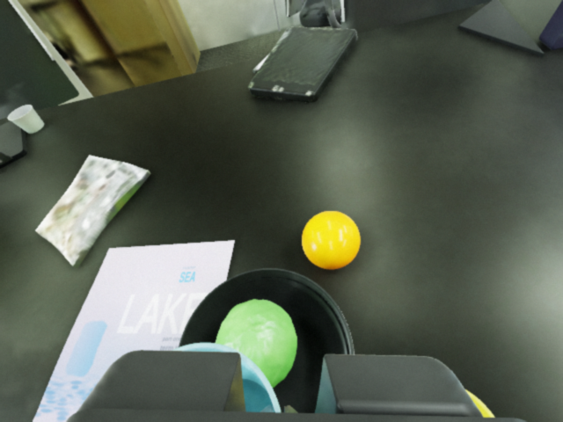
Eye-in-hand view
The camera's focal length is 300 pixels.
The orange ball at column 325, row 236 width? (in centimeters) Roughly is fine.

7 centimeters

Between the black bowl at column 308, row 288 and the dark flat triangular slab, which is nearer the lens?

the black bowl

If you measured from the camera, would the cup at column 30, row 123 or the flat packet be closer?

the flat packet

